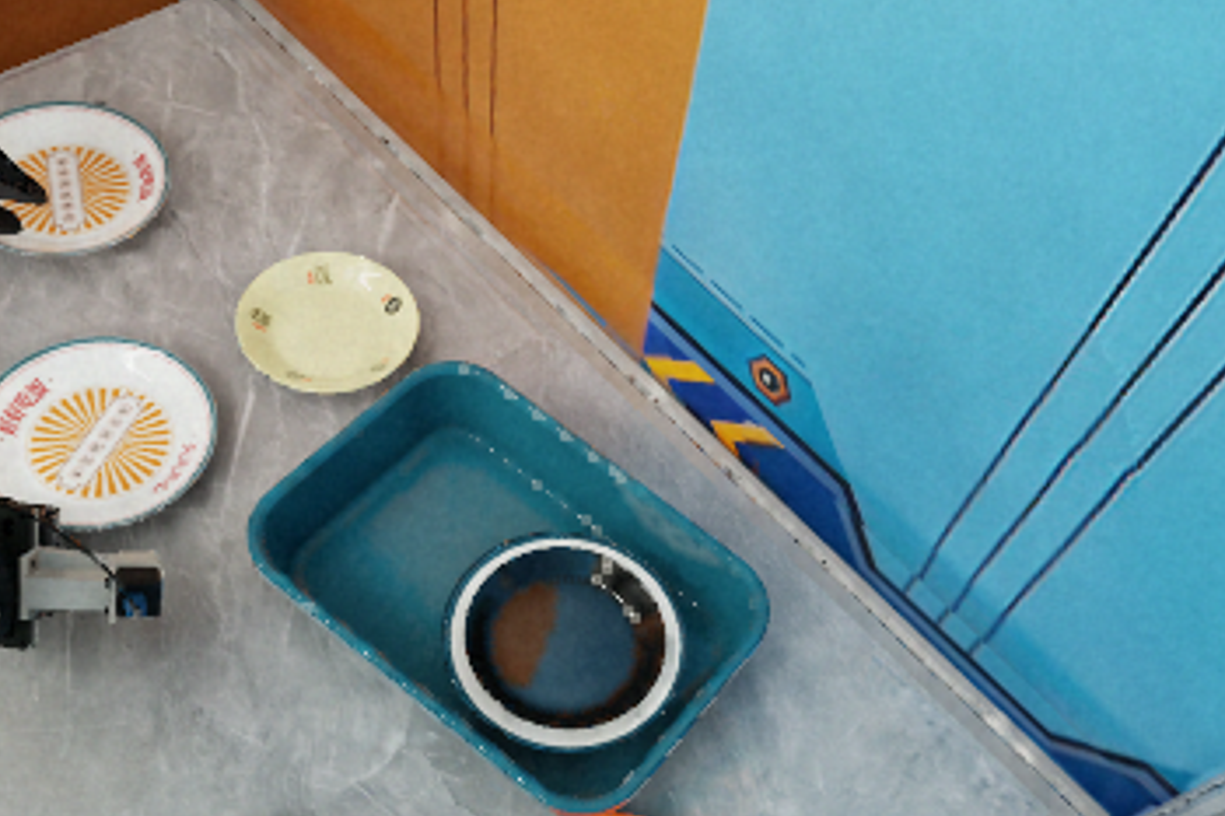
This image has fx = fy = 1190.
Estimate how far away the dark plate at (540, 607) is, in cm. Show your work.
True span: about 14.6 cm
Edge pixels: (465, 637), (665, 637)
Span in pixels = 665 - 465 = 200 px
Distance = focal length * true span / span in pixels = 1190 * 14.6 / 200 = 86.9 cm
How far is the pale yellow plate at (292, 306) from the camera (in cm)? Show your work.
True span: about 15.0 cm
Edge pixels: (234, 322), (420, 322)
Span in pixels = 420 - 234 = 186 px
Distance = focal length * true span / span in pixels = 1190 * 15.0 / 186 = 96.0 cm
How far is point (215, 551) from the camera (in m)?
0.92
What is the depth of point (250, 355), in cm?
97.3
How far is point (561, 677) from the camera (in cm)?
87.4
